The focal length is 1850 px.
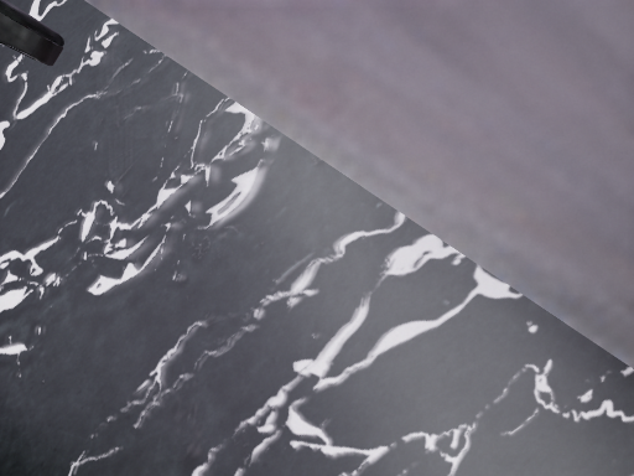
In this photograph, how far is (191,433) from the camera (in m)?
0.609

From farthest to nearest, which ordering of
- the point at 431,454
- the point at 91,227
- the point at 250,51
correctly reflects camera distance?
the point at 91,227, the point at 431,454, the point at 250,51

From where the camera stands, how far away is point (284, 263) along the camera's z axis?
0.623 meters

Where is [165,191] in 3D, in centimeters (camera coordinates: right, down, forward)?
(-5.5, -1.7, 67.7)

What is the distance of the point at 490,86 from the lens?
319 millimetres

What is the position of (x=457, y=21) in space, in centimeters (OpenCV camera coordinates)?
(2.3, -3.5, 30.1)

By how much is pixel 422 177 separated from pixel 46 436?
1.048 feet

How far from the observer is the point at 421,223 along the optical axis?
410 mm

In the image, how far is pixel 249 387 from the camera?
0.604 m

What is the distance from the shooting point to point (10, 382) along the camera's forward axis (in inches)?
26.54

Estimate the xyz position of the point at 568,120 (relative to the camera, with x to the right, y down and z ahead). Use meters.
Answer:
(0.045, -0.021, 0.328)

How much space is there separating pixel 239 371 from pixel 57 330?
9.4cm

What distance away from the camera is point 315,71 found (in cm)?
32.4

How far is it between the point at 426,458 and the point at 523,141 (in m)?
0.228

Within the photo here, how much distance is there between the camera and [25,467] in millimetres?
647

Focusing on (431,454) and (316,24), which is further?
(431,454)

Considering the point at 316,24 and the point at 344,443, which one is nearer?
the point at 316,24

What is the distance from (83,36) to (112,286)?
13.3 centimetres

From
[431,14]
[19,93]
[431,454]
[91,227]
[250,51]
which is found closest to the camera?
[431,14]

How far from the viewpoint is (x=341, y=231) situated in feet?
2.019

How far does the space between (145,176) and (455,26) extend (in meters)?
0.395

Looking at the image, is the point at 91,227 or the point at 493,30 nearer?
the point at 493,30

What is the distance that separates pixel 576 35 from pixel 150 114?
1.353 ft
